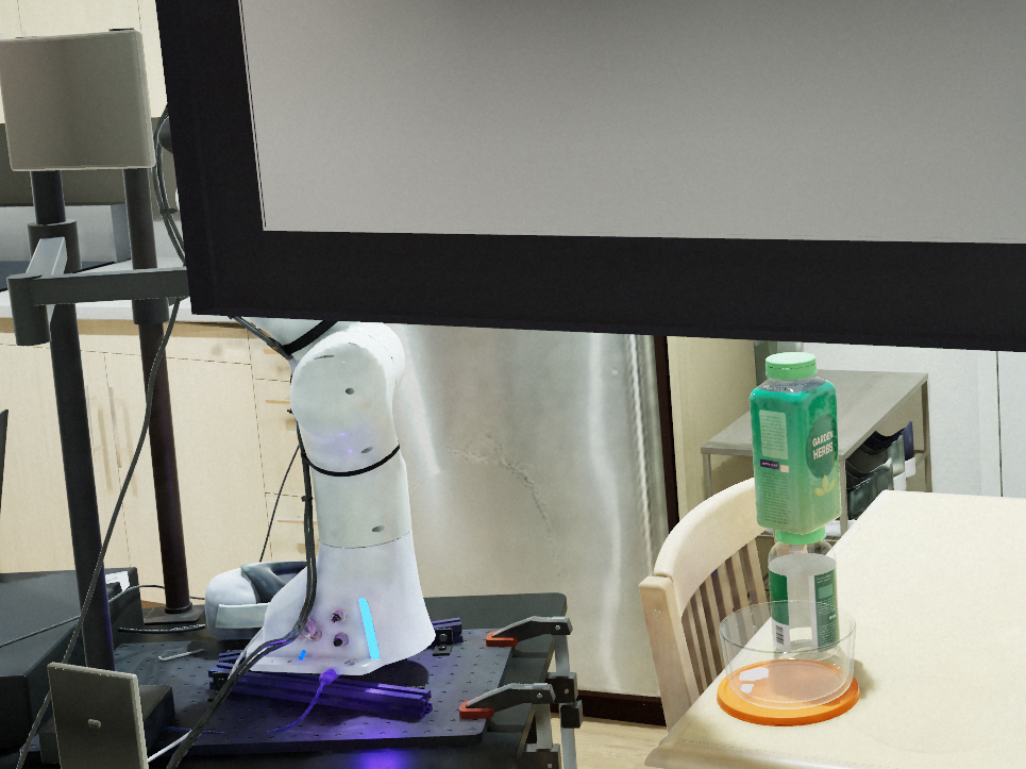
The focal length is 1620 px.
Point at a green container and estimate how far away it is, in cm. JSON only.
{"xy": [791, 448], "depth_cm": 181.8}
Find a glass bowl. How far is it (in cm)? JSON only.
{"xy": [781, 637], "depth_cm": 185.3}
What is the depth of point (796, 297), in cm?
75.2
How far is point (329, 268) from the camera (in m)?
0.86
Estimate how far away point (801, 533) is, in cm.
183.4
